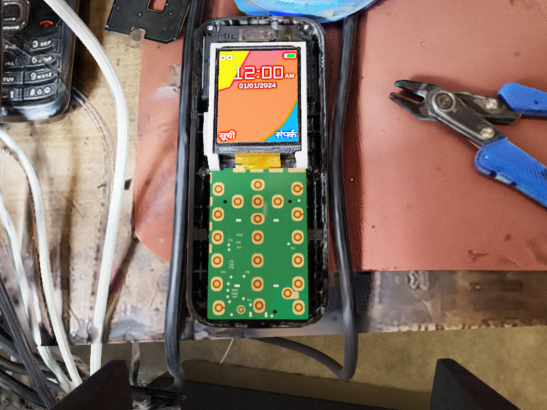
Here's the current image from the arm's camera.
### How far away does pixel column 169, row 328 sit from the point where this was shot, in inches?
7.3 inches

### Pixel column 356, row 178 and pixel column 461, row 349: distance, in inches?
35.1 inches

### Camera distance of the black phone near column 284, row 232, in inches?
7.0 inches

